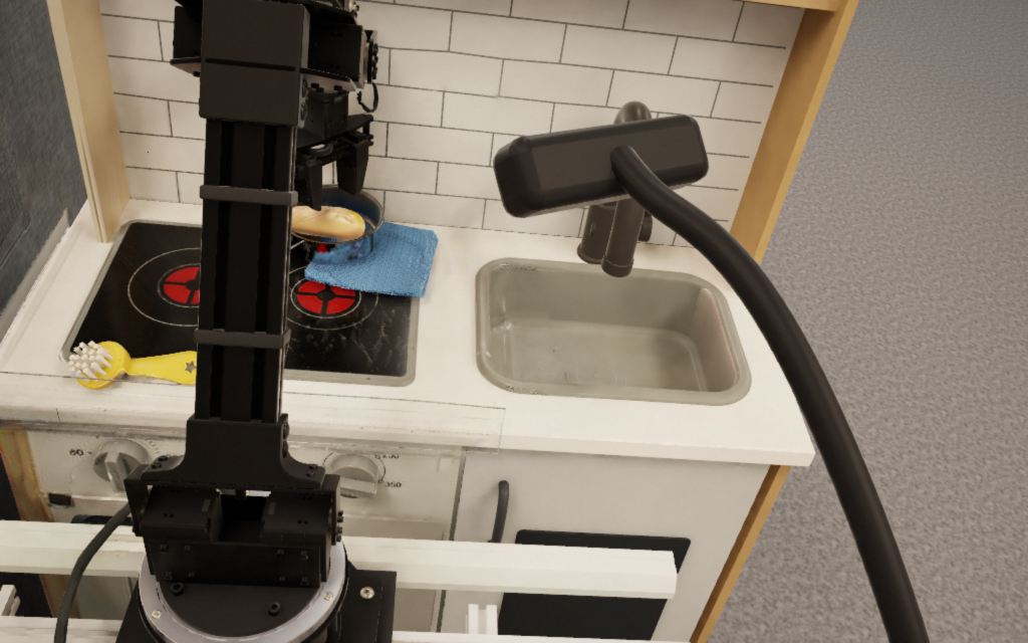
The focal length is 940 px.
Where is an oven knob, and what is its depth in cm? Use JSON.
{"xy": [355, 480], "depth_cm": 76.2}
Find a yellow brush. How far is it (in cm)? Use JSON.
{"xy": [103, 363], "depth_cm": 71.6}
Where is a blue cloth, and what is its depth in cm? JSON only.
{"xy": [403, 258], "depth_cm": 88.5}
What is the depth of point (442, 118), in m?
0.868
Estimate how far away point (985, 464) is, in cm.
171.1
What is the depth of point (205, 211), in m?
0.450
